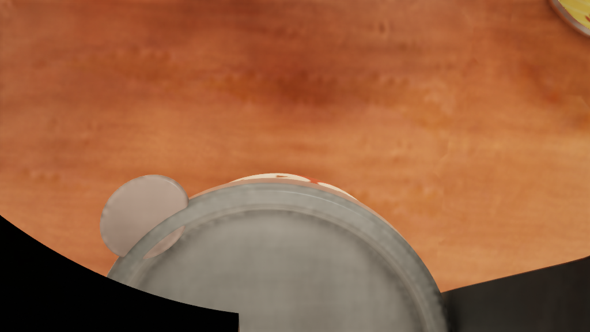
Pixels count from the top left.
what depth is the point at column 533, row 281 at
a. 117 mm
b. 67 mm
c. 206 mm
b

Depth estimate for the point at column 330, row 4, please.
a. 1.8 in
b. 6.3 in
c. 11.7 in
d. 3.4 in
b

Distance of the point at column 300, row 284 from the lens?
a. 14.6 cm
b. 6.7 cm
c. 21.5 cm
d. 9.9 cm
d

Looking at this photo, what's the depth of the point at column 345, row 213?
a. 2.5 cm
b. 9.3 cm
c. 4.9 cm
b

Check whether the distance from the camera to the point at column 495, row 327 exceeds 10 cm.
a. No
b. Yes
a

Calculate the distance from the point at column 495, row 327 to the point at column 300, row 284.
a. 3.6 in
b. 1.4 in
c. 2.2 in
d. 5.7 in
b

